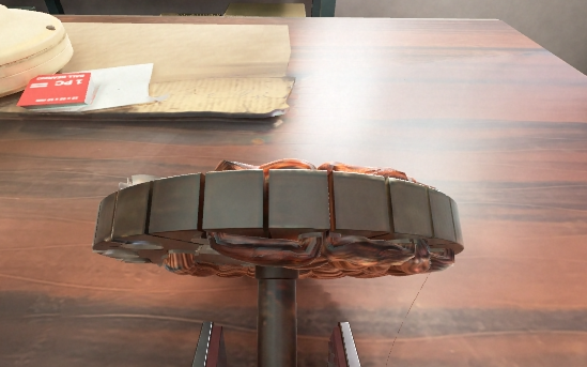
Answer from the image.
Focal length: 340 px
[INFO] viewer distance to the loose paper slip at (126, 82): 13.5 inches.
[INFO] viewer distance to the point at (256, 205): 2.9 inches.
[INFO] viewer distance to the armature at (352, 235): 3.2 inches.
[INFO] viewer distance to the point at (157, 51): 16.9 inches.
[INFO] viewer distance to the point at (266, 34): 19.1 inches.
[INFO] viewer distance to the point at (557, 31): 44.7 inches.
[INFO] measured depth of the point at (110, 216): 3.5 inches.
[INFO] depth of the point at (278, 340): 4.7 inches.
